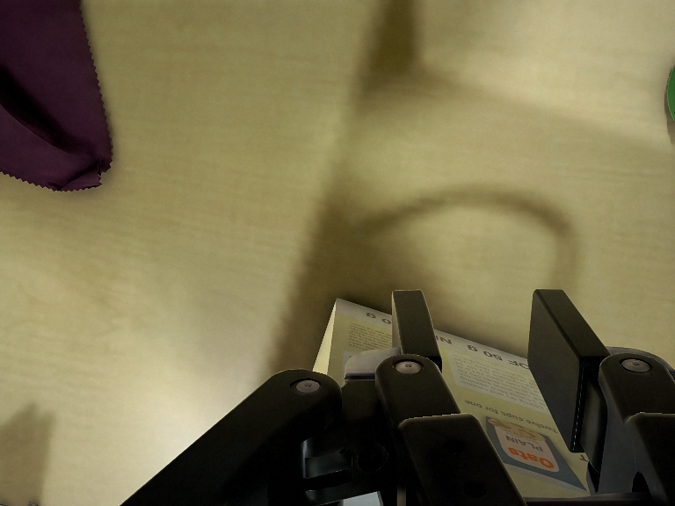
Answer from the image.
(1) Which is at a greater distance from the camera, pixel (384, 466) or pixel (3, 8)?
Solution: Looks like pixel (3, 8).
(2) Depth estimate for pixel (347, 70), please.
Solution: 39.1 cm.
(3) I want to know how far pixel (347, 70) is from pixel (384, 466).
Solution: 30.4 cm or so.
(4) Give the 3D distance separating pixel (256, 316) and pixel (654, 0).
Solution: About 29.3 cm.
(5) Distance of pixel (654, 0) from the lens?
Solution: Roughly 37.5 cm.
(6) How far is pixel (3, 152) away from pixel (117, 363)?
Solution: Straight line: 14.8 cm.
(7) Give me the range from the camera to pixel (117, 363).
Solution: It's roughly 44.3 cm from the lens.
